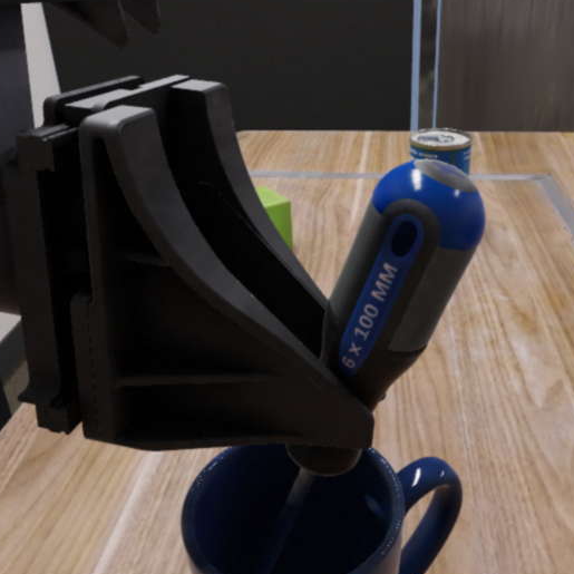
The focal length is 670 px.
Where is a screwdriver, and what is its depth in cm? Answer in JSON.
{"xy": [362, 333], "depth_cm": 19.3}
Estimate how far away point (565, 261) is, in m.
0.663
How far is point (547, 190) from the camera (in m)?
0.839
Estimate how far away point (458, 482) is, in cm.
29.2
